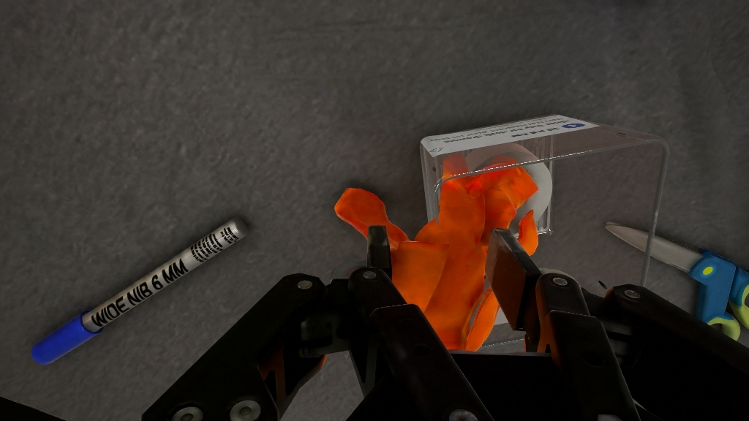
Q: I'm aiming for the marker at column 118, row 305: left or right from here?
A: Left, as far as I can tell.
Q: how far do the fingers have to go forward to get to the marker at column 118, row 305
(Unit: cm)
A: About 6.8cm.
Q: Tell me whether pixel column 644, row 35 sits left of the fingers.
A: nope
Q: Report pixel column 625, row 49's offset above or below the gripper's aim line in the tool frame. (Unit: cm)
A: It's 7.5cm up in the gripper's frame.
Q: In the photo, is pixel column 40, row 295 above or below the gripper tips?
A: In the photo, pixel column 40, row 295 is below the gripper tips.
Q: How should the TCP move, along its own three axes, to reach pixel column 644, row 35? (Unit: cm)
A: You'd move 12.1cm to the right, 8.2cm up and 8.9cm forward.
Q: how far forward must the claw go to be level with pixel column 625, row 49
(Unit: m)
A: 0.091m ahead.
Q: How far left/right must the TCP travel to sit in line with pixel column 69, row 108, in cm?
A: 18.3cm to the left or so.
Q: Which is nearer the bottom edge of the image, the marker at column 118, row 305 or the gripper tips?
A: The marker at column 118, row 305 is nearer the bottom of the image than the gripper tips.
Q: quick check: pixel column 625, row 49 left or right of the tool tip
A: Right, no doubt.
